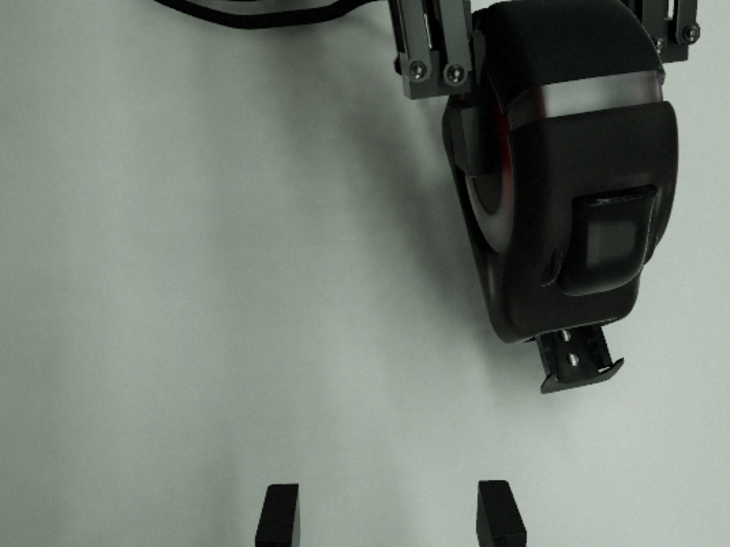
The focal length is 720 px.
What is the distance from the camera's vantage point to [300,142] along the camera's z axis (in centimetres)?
28.0

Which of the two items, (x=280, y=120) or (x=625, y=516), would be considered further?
(x=280, y=120)

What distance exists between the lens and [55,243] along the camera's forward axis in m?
0.264

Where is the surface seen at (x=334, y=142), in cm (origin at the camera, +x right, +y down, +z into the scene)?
(-1.1, -5.2, 28.1)

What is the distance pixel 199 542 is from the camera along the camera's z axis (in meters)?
0.230

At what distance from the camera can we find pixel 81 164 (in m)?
0.275

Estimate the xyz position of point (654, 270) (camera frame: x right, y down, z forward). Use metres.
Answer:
(0.109, -0.001, 0.264)

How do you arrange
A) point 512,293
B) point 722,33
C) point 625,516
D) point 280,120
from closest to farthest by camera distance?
point 512,293
point 625,516
point 280,120
point 722,33

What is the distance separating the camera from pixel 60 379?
24.7cm

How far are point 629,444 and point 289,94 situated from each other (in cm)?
18.3

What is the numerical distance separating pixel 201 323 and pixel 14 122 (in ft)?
0.366

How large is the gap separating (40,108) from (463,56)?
181 mm

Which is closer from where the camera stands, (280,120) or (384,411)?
(384,411)

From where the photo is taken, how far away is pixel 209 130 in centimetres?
28.1

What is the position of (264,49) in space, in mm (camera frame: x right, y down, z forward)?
(-41, -93, 295)

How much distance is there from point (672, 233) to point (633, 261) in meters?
0.102

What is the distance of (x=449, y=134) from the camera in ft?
0.786

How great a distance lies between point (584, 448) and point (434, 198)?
104mm

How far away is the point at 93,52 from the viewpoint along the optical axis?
0.961 feet

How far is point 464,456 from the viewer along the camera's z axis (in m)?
0.240

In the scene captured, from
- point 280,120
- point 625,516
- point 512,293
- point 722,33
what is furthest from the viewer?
point 722,33

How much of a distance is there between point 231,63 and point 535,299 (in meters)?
0.166
